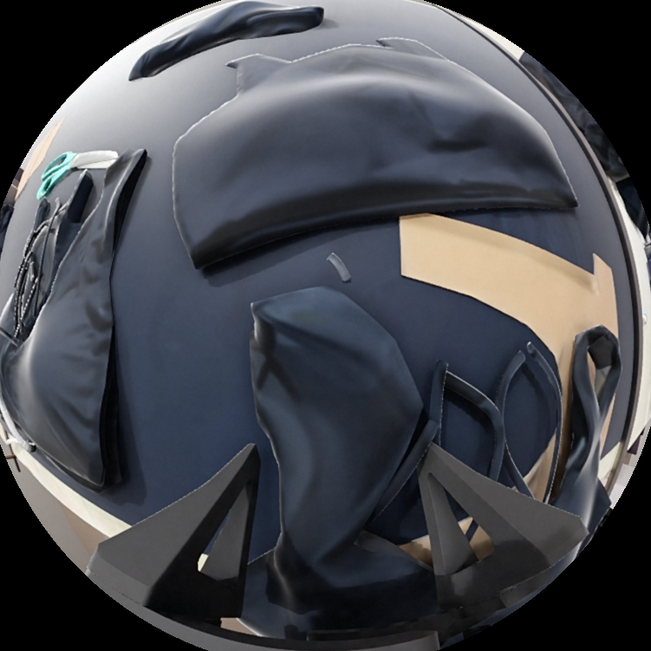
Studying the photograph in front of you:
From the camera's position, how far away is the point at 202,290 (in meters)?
0.11

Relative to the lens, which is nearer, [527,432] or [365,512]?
[365,512]

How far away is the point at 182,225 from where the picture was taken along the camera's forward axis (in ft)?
0.32

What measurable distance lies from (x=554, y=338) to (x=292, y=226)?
0.591 feet

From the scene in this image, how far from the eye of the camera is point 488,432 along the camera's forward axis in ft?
0.35

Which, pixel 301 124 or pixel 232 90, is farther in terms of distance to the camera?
pixel 232 90

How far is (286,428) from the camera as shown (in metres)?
0.08

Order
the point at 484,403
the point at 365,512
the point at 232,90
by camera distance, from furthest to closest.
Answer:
the point at 232,90 → the point at 484,403 → the point at 365,512

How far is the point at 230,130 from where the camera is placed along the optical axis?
89 millimetres

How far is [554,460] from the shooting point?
0.08 meters

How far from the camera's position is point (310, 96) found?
0.282ft

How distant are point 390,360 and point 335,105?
13.0cm

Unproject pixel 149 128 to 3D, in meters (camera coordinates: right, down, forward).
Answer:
(-0.156, -0.177, 0.115)

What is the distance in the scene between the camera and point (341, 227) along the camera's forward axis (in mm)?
110

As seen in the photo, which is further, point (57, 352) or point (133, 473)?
point (133, 473)

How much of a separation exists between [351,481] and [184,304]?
113 millimetres

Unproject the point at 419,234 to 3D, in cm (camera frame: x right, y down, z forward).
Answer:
(4.9, -4.7, 10.9)

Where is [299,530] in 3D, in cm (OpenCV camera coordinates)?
(-0.9, 7.2, 6.0)

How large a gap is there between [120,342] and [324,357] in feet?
0.41

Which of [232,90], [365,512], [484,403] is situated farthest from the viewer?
[232,90]

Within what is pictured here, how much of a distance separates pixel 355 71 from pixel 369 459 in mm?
252

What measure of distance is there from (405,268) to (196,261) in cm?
10.1

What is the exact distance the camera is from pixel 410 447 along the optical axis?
0.10 metres
